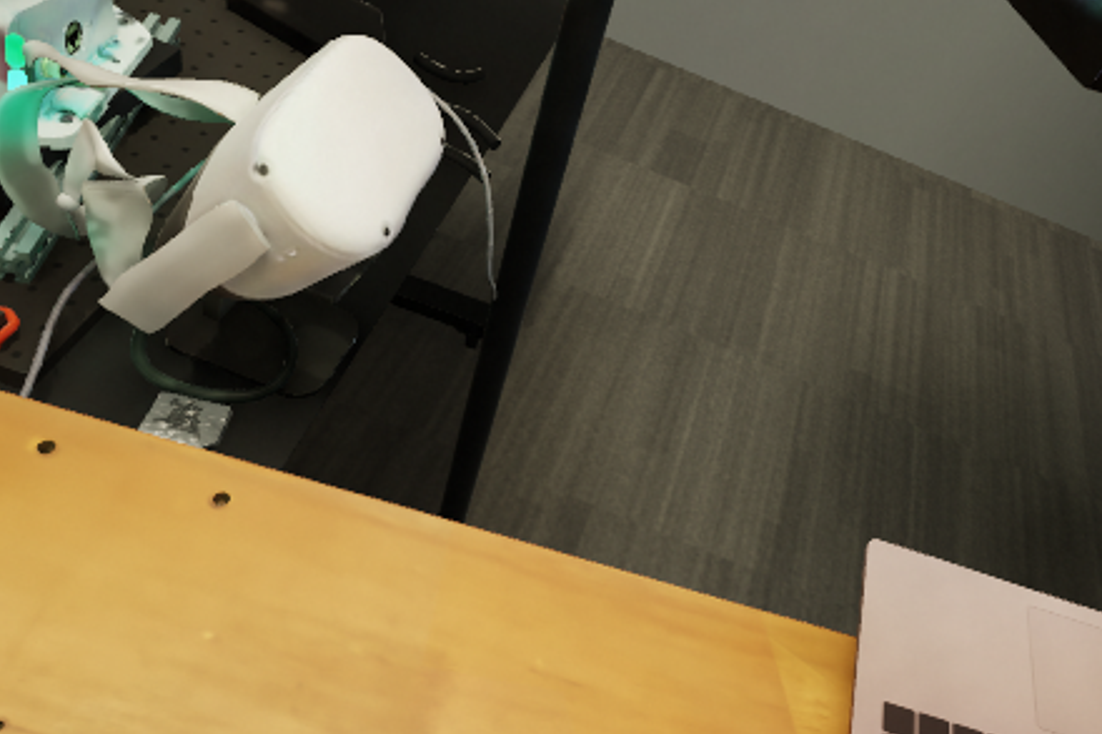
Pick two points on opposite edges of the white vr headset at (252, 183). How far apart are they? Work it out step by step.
True size ≈ 24.3 cm
Opposite edges: (5, 188), (425, 181)
Apparent size = √((425 - 5)² + (188 - 181)²) = 420 px
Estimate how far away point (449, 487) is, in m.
1.103
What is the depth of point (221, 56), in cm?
82.6
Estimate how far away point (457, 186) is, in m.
0.818
